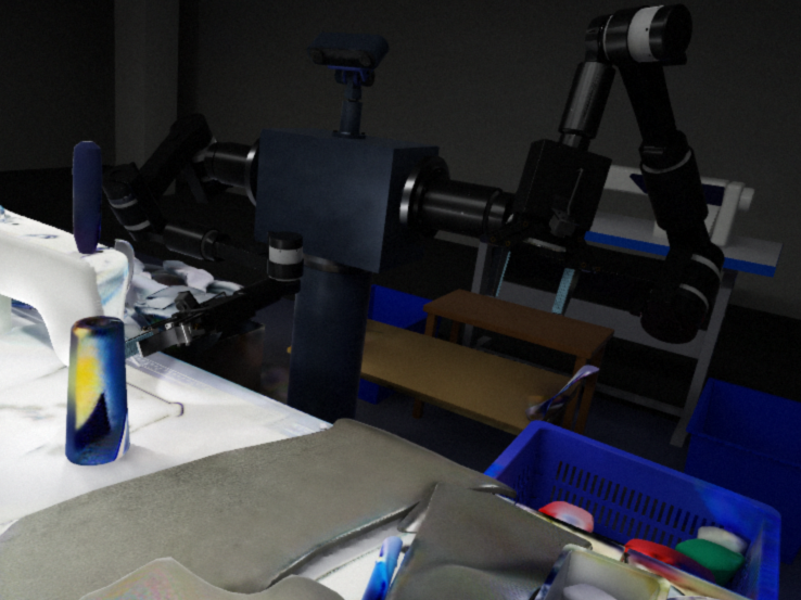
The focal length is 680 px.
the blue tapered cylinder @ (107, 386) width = 6.8 cm
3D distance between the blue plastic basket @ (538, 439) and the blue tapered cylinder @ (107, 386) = 90.4 cm
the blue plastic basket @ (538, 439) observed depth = 135.8 cm
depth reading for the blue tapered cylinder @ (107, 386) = 80.1 cm
